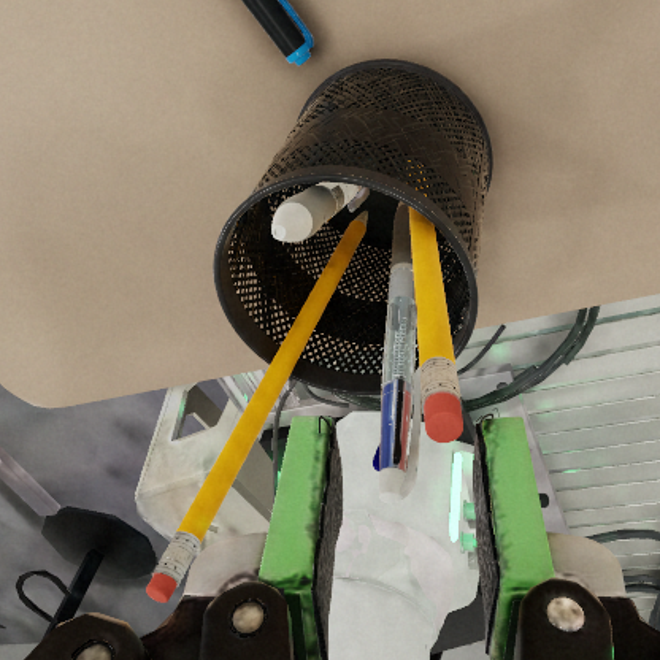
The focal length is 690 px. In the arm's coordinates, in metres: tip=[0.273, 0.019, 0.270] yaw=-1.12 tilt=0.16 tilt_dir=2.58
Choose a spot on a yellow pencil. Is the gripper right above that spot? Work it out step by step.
Yellow pencil: at (191, 540)
Going straight down, the gripper lands at: (469, 114)
Gap right in the image ~ -0.058 m
Gap up in the image ~ -0.052 m
Image right, in the arm's axes = (cos(yaw), sin(yaw)) = (cos(-1.12), sin(-1.12)) = (0.436, -0.900)
Image up, in the arm's axes = (-sin(yaw), cos(yaw)) = (0.900, 0.436)
Move = gap right * image right + gap up * image up = -0.058 * (0.436, -0.900) + (-0.052) * (0.900, 0.436) = (-0.072, 0.030) m
Target = tip + move = (0.273, 0.019) + (-0.072, 0.030) = (0.201, 0.049) m
Distance to move = sqrt((-0.072)**2 + 0.030**2) = 0.078 m
Lined up (within 0.02 m)? 0.078 >= 0.02, so no
